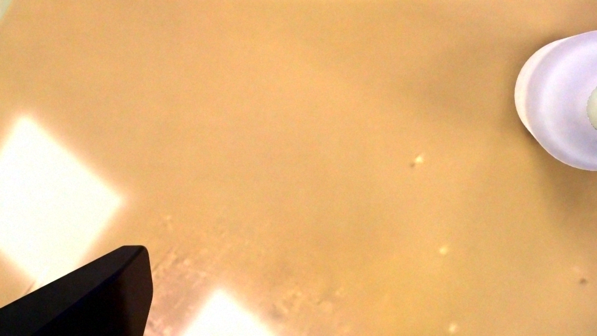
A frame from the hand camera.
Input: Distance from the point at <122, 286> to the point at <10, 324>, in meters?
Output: Roughly 0.021 meters.
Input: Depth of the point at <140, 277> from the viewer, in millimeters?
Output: Estimated at 104 millimeters.
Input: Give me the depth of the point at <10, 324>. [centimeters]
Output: The depth is 7.6 centimeters.
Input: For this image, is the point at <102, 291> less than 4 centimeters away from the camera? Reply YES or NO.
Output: NO
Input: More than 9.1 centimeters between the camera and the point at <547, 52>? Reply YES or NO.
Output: YES
